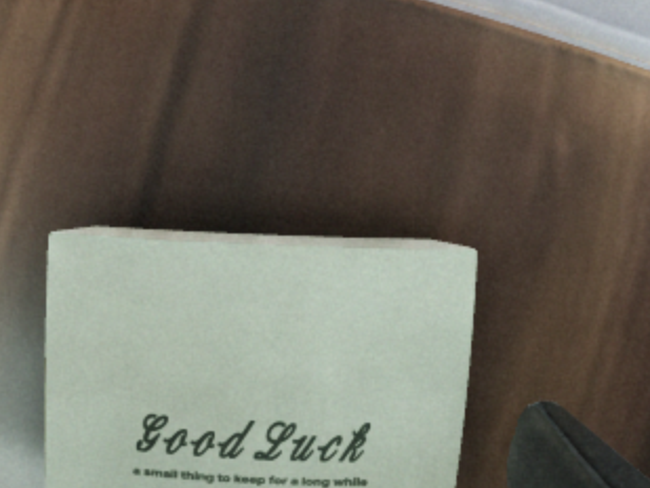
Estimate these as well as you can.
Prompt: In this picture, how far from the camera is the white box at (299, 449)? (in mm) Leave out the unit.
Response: 120

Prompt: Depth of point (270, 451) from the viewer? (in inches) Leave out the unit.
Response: 4.7

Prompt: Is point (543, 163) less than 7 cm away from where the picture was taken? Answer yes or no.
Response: No.

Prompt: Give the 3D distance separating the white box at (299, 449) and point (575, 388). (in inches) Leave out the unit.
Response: 3.1

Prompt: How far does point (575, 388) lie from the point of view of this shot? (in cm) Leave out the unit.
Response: 16.1

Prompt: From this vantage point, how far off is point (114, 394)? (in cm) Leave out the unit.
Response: 11.6

